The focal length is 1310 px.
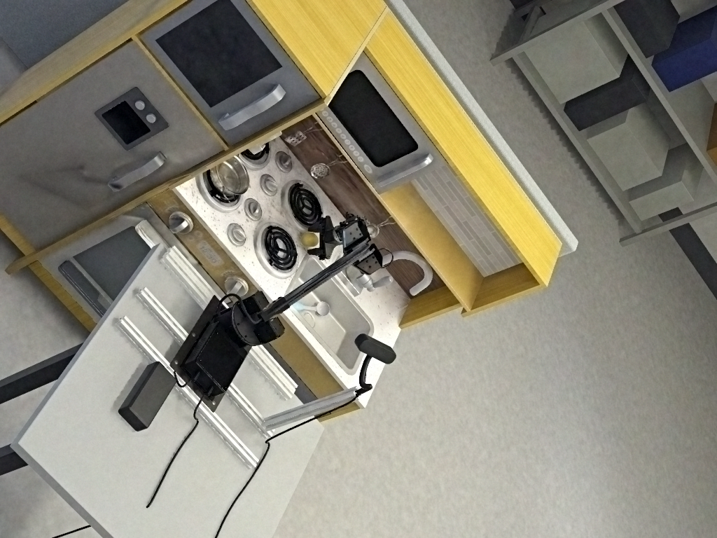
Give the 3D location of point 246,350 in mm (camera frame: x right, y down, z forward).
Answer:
(-225, 164, 2644)

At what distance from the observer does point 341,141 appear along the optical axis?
2.858 m

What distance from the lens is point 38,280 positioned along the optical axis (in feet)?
10.521

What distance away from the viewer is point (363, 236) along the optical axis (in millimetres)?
2638

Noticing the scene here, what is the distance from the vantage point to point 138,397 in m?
2.376

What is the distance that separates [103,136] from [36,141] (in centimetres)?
17.7

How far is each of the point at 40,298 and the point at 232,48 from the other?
0.988m

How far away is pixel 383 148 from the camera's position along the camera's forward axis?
2842 mm

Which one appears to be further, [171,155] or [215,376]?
[171,155]

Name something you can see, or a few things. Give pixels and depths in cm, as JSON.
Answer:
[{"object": "tap spout", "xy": [426, 280], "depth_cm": 305.8}, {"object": "gray fridge door", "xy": [131, 143], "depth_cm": 276.5}, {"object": "microwave door", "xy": [402, 157], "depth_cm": 283.1}, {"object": "silver metal pot", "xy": [230, 183], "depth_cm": 289.2}, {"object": "freezer door", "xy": [251, 74], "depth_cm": 255.0}]

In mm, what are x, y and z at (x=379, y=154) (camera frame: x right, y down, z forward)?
(47, -249, 2856)

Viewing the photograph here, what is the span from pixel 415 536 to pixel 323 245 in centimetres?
132.5

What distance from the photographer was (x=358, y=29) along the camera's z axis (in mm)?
2678

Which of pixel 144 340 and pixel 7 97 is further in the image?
pixel 7 97

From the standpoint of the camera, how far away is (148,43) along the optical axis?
2.584 m

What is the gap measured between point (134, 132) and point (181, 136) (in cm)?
14.8

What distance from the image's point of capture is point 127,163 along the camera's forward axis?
280.9cm

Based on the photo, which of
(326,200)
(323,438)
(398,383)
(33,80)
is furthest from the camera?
(398,383)
